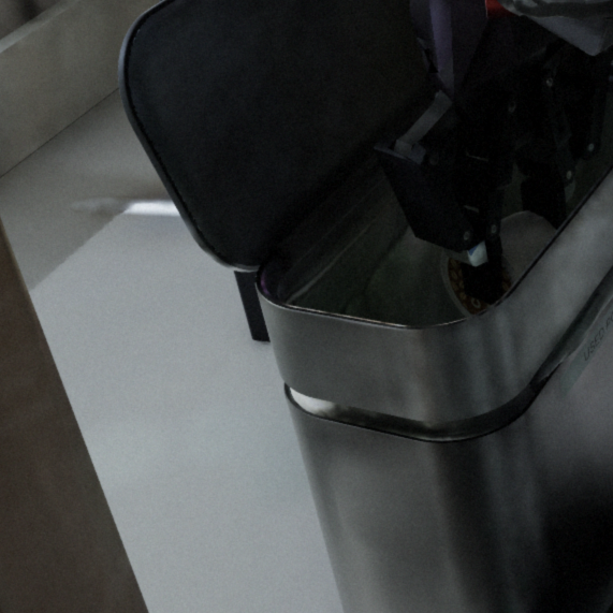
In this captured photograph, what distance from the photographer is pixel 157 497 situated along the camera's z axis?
0.808 metres

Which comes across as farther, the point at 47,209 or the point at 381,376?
the point at 47,209

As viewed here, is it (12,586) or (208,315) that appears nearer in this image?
(12,586)

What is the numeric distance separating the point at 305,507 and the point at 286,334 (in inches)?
9.77

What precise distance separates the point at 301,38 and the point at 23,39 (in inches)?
27.45

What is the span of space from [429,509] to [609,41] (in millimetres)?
207

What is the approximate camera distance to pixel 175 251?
105.7 cm

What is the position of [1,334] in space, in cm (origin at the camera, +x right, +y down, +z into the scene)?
(-5.9, 0.5, 26.1)

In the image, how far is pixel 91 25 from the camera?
4.333ft

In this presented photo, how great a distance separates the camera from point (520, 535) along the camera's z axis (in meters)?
0.565

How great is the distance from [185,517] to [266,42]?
314 millimetres

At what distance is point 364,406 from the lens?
1.790ft

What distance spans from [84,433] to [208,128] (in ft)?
1.213

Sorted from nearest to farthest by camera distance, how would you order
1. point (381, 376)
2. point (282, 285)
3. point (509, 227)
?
point (381, 376), point (282, 285), point (509, 227)

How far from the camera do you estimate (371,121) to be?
64.0 centimetres

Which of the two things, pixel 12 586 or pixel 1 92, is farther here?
pixel 1 92

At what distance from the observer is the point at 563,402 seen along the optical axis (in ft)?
1.869

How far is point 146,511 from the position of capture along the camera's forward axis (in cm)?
80.0

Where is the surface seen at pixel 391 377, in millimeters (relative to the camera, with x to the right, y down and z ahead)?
(33, 28, 527)

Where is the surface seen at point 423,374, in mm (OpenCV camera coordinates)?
(45, 26, 518)

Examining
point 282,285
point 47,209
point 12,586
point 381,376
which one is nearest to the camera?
point 12,586

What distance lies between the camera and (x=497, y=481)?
21.50 inches

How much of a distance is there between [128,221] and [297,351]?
1.941 feet
